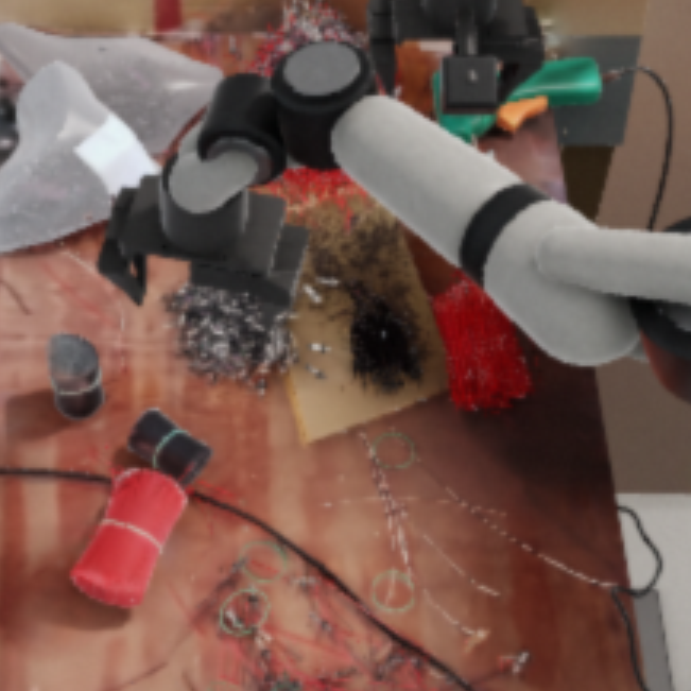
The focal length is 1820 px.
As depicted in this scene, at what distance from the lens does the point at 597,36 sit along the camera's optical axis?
1762mm

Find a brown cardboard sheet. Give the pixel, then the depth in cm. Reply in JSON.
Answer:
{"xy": [320, 415], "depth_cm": 148.4}

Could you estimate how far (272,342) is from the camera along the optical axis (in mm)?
1514

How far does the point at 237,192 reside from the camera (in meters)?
1.175

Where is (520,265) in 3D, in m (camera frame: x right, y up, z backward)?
(0.094, 0.043, -0.975)

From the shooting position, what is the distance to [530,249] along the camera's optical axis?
97.4 cm

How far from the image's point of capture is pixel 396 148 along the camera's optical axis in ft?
3.412

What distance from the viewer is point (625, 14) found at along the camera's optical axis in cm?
174.1

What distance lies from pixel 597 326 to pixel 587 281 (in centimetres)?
2.5

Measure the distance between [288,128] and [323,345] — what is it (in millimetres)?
447

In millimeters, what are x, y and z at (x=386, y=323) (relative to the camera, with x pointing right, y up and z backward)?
(35, 19, -1538)

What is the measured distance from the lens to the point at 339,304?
1552 mm

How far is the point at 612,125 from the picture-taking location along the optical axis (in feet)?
6.058
